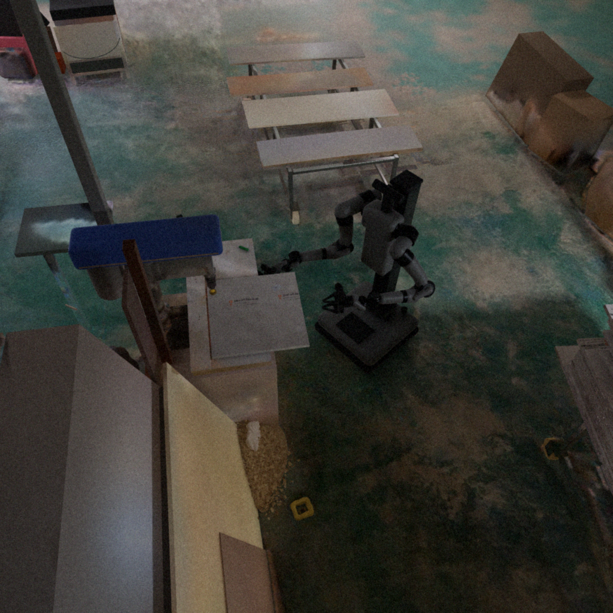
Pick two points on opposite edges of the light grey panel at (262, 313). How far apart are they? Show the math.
Actual span ≈ 43.9 cm
Endpoints: (209, 320), (302, 308)
Span in pixels = √((302 - 209)² + (320 - 308)²) = 94 px
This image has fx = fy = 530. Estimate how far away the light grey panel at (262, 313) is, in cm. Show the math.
Distance from the camera = focal length · actual span / span in pixels = 530 · 43.9 / 94 = 247.5 cm
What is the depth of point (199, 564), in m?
1.992
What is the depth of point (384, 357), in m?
3.276
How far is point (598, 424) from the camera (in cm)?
233.3
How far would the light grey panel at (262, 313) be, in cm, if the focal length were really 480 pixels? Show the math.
Distance from the camera = focal length · actual span / span in pixels = 480 · 43.9 / 94 = 224.2 cm
